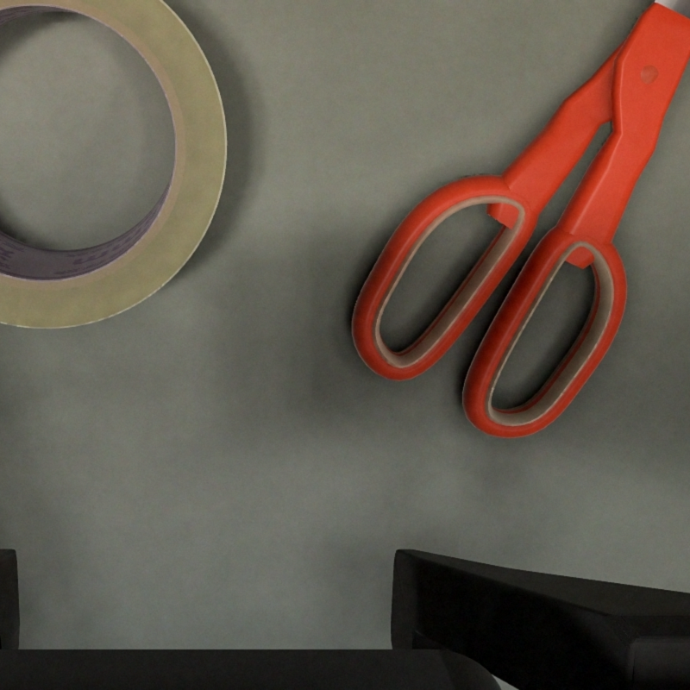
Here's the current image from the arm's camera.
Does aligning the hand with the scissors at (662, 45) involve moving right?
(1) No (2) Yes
2

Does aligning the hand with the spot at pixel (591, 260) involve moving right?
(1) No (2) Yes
2

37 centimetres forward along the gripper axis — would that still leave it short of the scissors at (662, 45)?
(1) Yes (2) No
2

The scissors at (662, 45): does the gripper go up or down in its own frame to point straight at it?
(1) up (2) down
1

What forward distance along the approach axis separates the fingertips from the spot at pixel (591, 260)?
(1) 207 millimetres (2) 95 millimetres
1

